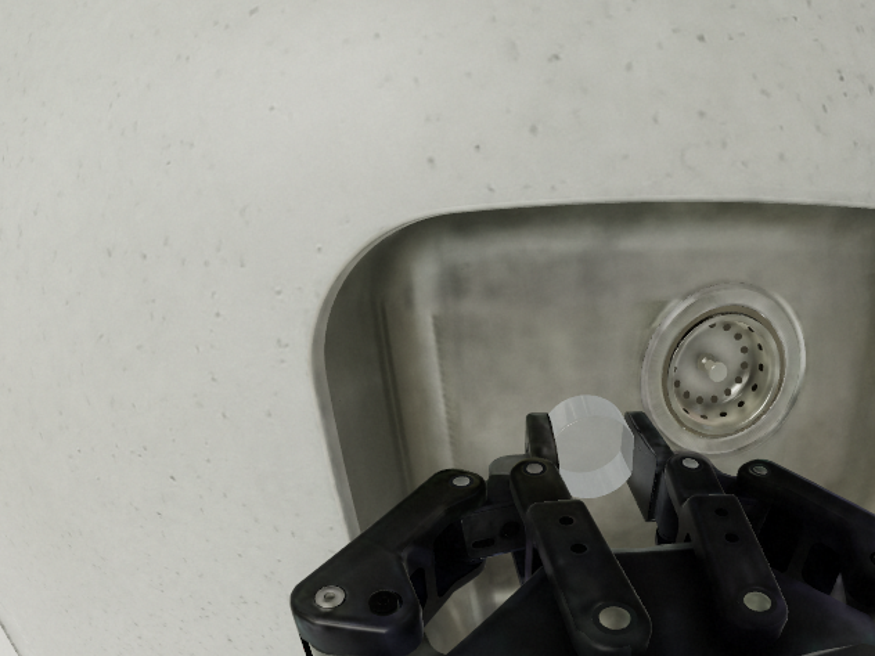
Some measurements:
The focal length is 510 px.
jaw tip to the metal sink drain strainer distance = 19.7 centimeters.
